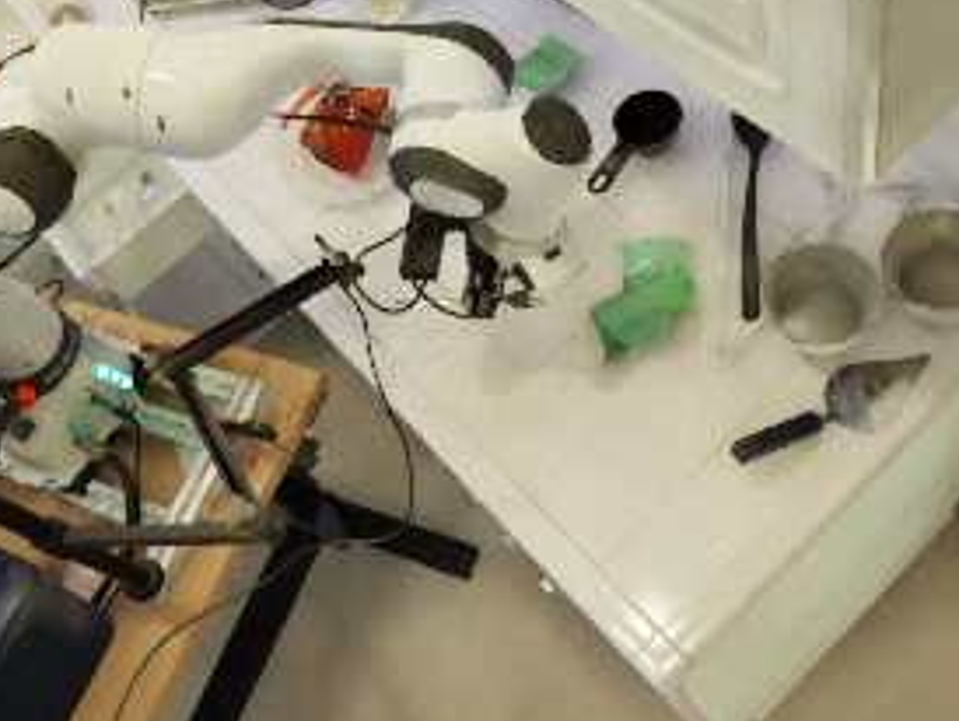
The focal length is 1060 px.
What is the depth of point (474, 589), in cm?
209.6
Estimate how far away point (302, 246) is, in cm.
142.5
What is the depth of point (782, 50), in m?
0.662
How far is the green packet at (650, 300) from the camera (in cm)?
125.8
